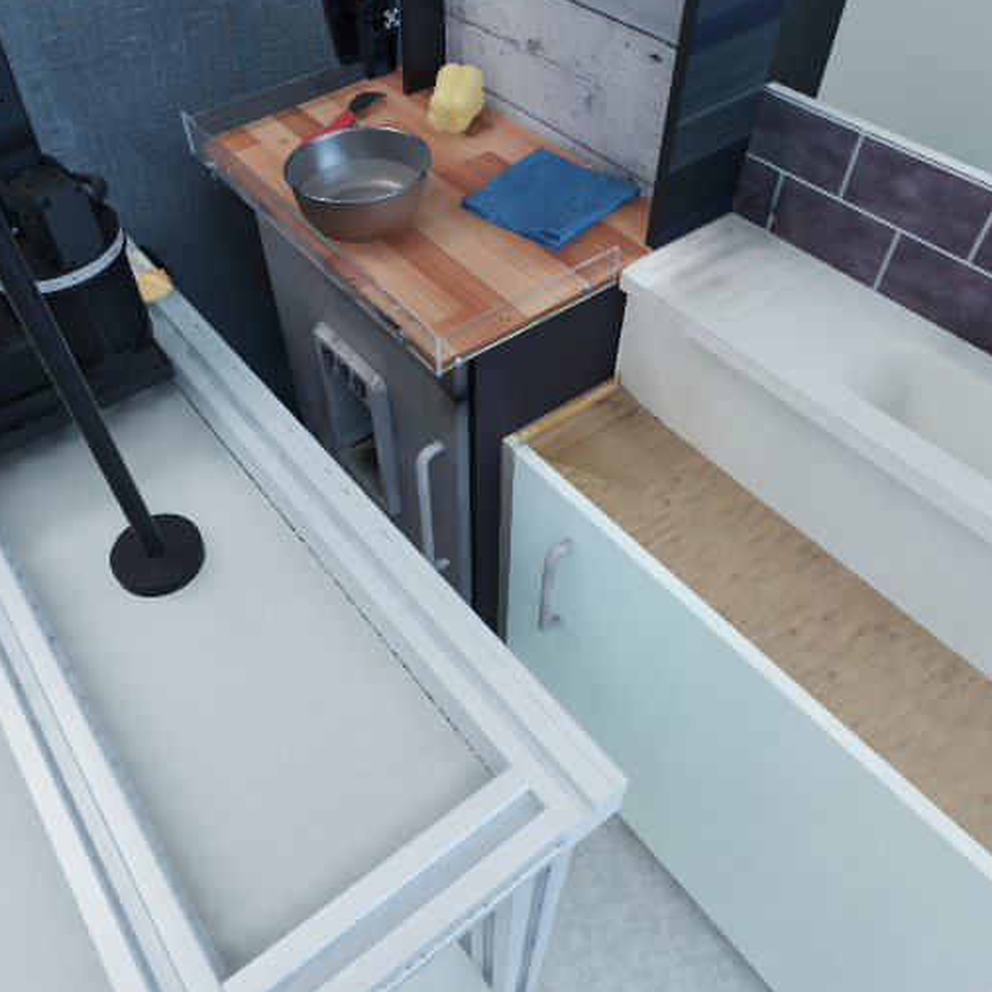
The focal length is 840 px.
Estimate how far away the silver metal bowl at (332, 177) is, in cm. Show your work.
True span ≈ 10.7 cm
Edges: (288, 184), (425, 184)
Apparent span = 425 - 288 = 137 px
Depth = focal length * true span / apparent span = 840 * 10.7 / 137 = 65.6 cm
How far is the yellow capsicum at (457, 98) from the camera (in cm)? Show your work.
True span ≈ 6.1 cm
Edges: (450, 133), (465, 64)
Apparent span = sqrt((465 - 450)^2 + (133 - 64)^2) = 71 px
Depth = focal length * true span / apparent span = 840 * 6.1 / 71 = 72.2 cm
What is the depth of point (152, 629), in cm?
52.0
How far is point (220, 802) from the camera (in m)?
0.449
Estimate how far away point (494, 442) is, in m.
0.698
